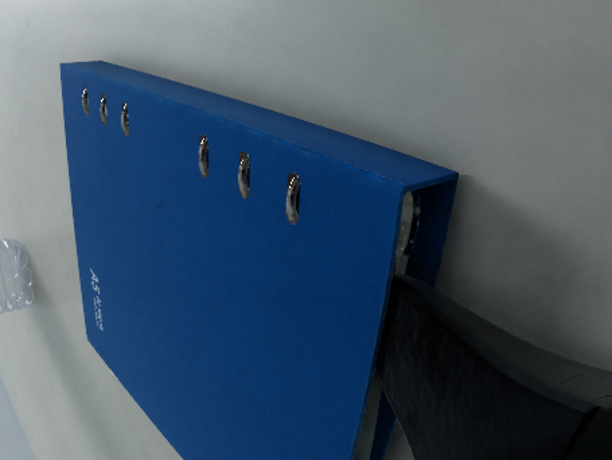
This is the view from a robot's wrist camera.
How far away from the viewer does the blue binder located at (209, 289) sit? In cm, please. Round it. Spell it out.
seventeen centimetres
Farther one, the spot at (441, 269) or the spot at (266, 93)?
the spot at (266, 93)
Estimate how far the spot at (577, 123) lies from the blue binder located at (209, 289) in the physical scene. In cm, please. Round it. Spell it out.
twelve centimetres
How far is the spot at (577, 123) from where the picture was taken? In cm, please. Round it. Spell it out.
ten centimetres
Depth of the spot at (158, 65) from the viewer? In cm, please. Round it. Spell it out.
twenty-one centimetres
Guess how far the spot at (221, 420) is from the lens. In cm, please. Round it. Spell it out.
nineteen centimetres
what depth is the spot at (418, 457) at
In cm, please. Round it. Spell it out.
eleven centimetres
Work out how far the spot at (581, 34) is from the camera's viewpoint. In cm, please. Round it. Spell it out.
ten centimetres
